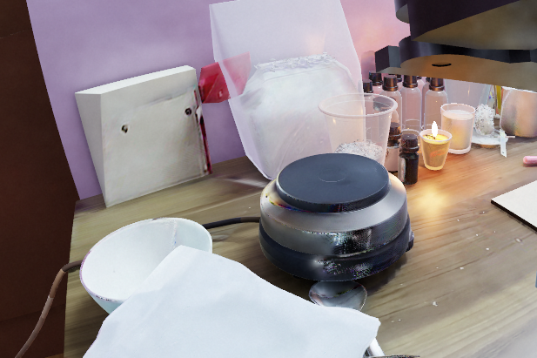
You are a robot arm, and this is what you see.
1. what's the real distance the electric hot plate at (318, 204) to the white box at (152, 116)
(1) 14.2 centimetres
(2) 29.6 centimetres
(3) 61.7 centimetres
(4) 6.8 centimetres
(2) 29.6 centimetres
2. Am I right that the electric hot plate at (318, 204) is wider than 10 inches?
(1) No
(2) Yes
(1) No
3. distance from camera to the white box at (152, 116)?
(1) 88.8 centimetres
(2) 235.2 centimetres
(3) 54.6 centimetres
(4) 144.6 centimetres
(3) 54.6 centimetres
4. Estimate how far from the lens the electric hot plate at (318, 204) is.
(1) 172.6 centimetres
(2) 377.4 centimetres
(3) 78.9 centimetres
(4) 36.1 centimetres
(4) 36.1 centimetres
